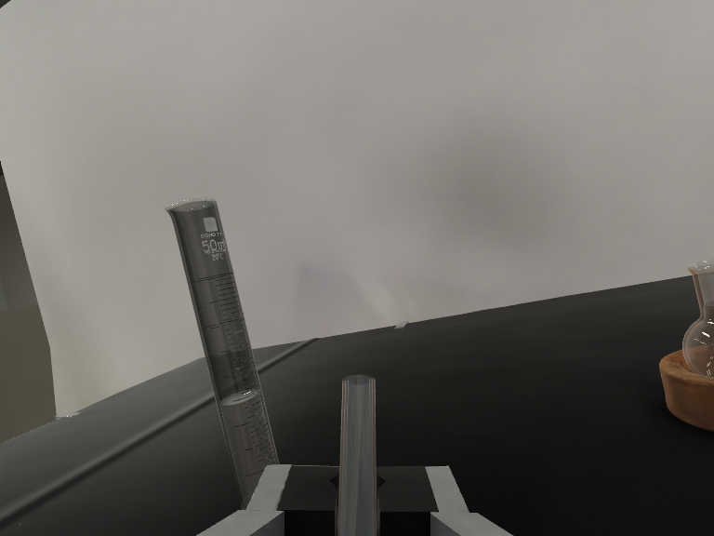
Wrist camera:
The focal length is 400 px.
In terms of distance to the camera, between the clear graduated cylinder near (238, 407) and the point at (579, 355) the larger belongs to the point at (579, 355).
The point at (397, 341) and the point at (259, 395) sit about eighteen inches from each other.
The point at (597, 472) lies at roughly nine inches from the camera.
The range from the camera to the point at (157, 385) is thirty-one inches.
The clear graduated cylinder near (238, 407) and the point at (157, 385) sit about twenty-six inches from each other.
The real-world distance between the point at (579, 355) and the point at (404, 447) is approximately nine inches.
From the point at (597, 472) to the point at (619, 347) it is nine inches.
